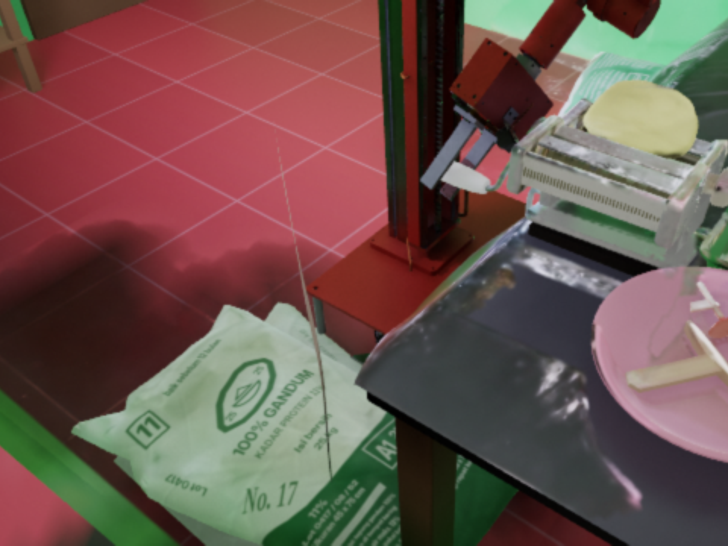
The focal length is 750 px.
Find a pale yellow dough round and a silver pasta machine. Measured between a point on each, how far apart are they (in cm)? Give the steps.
Pale yellow dough round: at (646, 103), depth ≈ 80.8 cm
Silver pasta machine: at (643, 231), depth ≈ 82.6 cm
Gap in the image plane ≈ 13.6 cm
Depth gap = 82.6 − 80.8 = 1.8 cm
Straight-line distance = √(gap in the image plane² + depth gap²) = √(13.6² + 1.8²) = 13.7 cm
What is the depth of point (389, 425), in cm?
143.7
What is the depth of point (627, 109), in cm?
80.9
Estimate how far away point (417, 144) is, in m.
1.490
